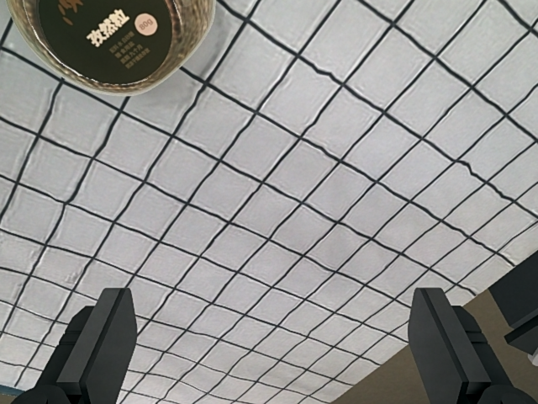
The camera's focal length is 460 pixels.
Operator: Depth estimate for the spot at (9, 215), please.
Robot: 35.2cm.
Operator: Gripper needs to face the spot at (477, 23). What's the shift across and up/down?
Robot: Right 12.8cm and up 6.1cm.
Operator: how far from the spot at (252, 244) are the gripper tips right now
Robot: 24.6cm.
Operator: If the end effector travels 10cm straight along where it's pointed, does it stop short of the spot at (477, 23)?
Robot: Yes.
Operator: The spot at (9, 215) sideways from the fingers: how far?
Robot: Left 19.8cm.
